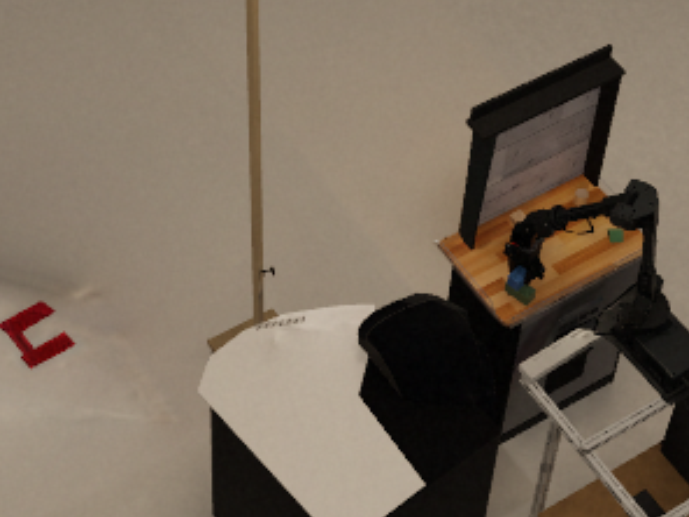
What's the z-distance of point (x=268, y=497) from the camera? Answer in meters. Return JSON.
Answer: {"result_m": 3.42}
what is distance between the white-topped black box at pixel (x=322, y=478) and point (x=282, y=322)
Answer in meters. Return JSON.
Answer: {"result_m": 0.37}
depth from camera for the white-topped black box at pixel (x=322, y=478)
Answer in meters. Return JSON.
Answer: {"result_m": 3.30}
What's the camera's distance to point (x=676, y=324)? Answer in meters. Return JSON.
Answer: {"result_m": 3.45}
Quick one: depth of point (x=557, y=285)? Answer in meters. Return JSON.
Answer: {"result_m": 3.54}
How far does point (x=424, y=380) sit from point (x=268, y=497)? Answer in meters. Return JSON.
Answer: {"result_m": 0.39}
Could you work out the distance between point (x=557, y=285) and point (x=336, y=336)? Answer in meters. Return JSON.
Answer: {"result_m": 0.47}
What's the camera's distance to point (x=282, y=322)? Answer in meters. Return JSON.
Answer: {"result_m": 3.52}
